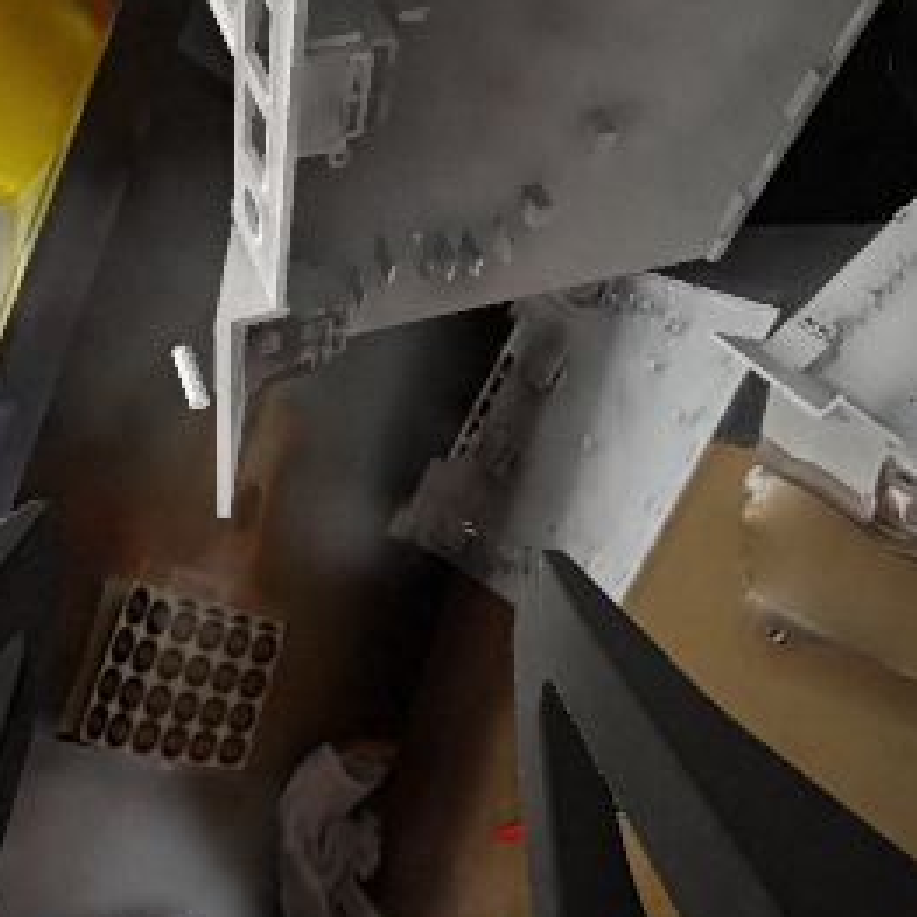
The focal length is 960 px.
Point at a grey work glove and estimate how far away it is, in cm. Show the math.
Location: (337, 904)
Edge pixels: (280, 867), (373, 865)
Span in the image = √((373 − 280)² + (867 − 865)²) = 93 px
True span ≈ 6.1 cm
Depth = focal length × true span / span in the image = 960 × 6.1 / 93 = 63.0 cm
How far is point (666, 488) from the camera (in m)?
0.562
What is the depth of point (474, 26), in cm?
16.8
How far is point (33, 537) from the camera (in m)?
0.101
